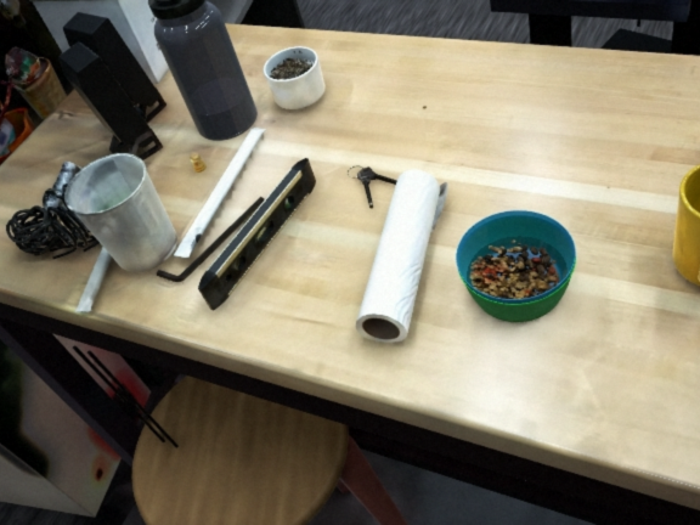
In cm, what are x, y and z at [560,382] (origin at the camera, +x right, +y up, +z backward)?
(20.2, -11.4, -70.6)

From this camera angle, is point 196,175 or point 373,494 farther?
point 373,494

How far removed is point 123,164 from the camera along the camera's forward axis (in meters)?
0.907

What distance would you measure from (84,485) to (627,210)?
58.53 inches

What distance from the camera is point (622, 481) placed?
2.156ft

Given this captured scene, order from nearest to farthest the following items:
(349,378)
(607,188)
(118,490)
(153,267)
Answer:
(349,378) < (607,188) < (153,267) < (118,490)

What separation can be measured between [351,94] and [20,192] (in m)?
0.504

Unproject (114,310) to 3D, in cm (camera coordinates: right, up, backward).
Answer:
(-28.2, -5.8, -89.8)

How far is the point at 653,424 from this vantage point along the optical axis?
2.164 ft

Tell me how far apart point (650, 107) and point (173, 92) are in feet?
2.314

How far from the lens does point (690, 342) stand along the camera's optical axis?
0.703m

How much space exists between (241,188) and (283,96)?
0.160 metres

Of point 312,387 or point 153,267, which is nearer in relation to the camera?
point 312,387

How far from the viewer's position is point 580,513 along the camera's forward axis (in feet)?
4.438

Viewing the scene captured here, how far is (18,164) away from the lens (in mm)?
1141

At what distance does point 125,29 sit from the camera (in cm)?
113.1

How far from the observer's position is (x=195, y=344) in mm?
838
